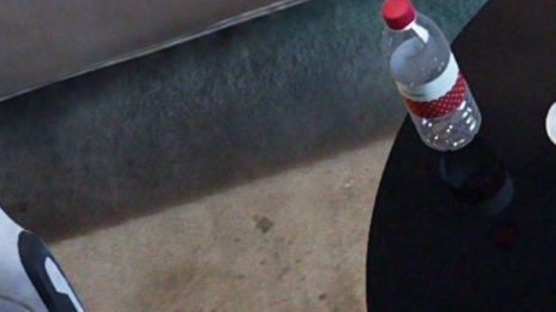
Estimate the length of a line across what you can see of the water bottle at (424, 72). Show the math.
True span: about 6.3 cm
Edges: (397, 86), (454, 59)
Span in the image = sqrt((454 - 397)^2 + (86 - 59)^2) = 63 px
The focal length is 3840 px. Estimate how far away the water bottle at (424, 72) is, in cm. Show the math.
Depth = focal length * true span / span in the image = 3840 * 6.3 / 63 = 384.0 cm
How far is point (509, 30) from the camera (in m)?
3.970
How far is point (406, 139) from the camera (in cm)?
393.5
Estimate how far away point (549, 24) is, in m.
3.955
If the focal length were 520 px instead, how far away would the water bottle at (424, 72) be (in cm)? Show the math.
Depth = focal length * true span / span in the image = 520 * 6.3 / 63 = 52.0 cm
